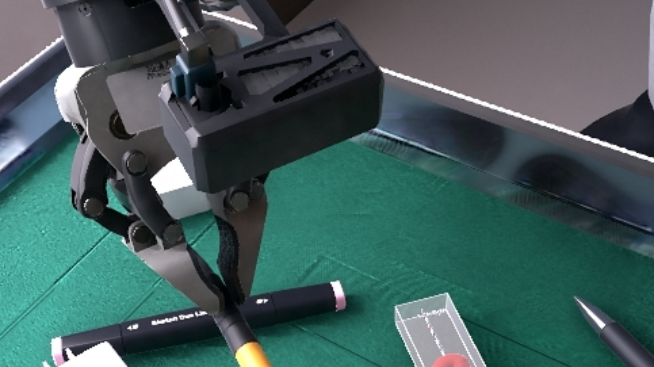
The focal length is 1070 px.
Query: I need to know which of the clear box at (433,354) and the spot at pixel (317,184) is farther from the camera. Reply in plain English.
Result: Farther: the spot at pixel (317,184)
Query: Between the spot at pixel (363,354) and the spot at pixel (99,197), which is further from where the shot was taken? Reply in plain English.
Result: It would be the spot at pixel (363,354).
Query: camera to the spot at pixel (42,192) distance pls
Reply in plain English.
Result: Roughly 64.3 cm from the viewpoint.
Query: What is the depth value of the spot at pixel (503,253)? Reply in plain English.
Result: About 59.0 cm.
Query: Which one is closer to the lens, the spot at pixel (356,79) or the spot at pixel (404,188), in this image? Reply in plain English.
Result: The spot at pixel (356,79), I think.
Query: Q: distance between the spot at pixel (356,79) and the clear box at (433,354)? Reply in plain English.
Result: About 21.9 cm apart.
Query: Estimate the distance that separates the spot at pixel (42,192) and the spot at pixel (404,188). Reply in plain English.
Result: I get 21.8 cm.
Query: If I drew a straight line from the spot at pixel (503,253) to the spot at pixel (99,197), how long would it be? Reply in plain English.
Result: I get 24.7 cm.
